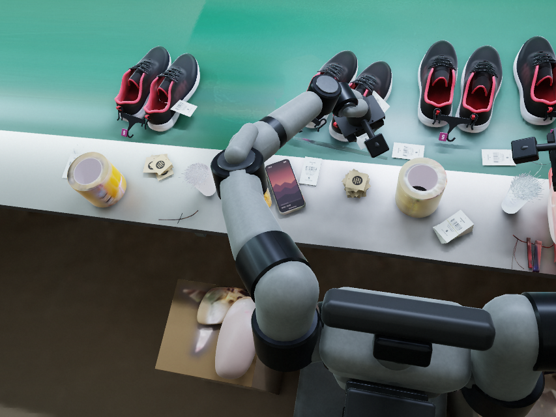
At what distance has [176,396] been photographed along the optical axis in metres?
1.851

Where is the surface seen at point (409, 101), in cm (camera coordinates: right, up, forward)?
(36.7, 29.7, 137.8)

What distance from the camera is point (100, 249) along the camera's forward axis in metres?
2.134

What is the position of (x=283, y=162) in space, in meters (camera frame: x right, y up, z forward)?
(0.016, 0.123, 1.322)

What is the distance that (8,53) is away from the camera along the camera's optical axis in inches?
66.02

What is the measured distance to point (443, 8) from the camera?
4.872ft

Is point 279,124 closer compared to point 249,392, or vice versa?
point 279,124

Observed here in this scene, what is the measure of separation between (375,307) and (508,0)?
131.4 centimetres

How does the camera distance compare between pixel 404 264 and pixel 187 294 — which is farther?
pixel 404 264

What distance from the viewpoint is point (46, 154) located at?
4.806 feet

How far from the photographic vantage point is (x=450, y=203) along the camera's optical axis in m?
1.227

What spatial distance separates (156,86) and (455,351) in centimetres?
114.9

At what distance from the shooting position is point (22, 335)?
2.032 m

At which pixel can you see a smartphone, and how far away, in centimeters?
(281,190), 129.1 centimeters

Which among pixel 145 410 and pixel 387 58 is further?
pixel 145 410

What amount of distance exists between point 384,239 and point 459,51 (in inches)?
24.47

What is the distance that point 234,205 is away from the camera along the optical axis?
0.721 metres

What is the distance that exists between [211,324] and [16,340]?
3.690ft
